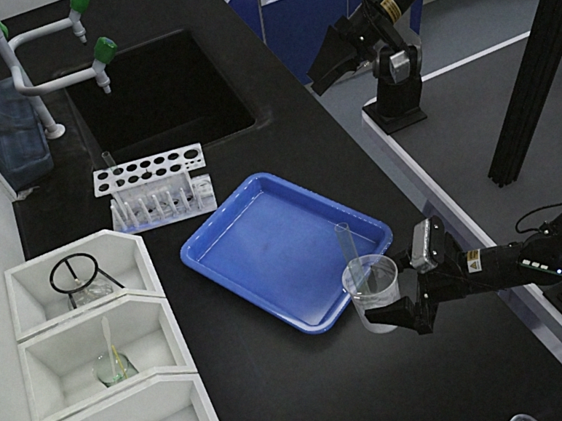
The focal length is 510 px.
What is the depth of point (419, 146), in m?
1.108
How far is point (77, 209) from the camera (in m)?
1.131
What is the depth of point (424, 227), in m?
0.635
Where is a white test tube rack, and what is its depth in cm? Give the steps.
Pixel: (122, 206)
Edge pixels: (111, 203), (209, 176)
Size in the image = sqrt((209 - 111)**2 + (203 - 176)**2) = 102 px
Physical size ~ 22.4 cm
Distance = focal length * physical size / size in the image = 510 * 22.4 / 102 = 112.0 cm
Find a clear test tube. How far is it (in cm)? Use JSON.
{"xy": [344, 235], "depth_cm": 67.4}
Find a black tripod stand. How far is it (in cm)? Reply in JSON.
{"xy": [70, 294], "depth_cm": 84.0}
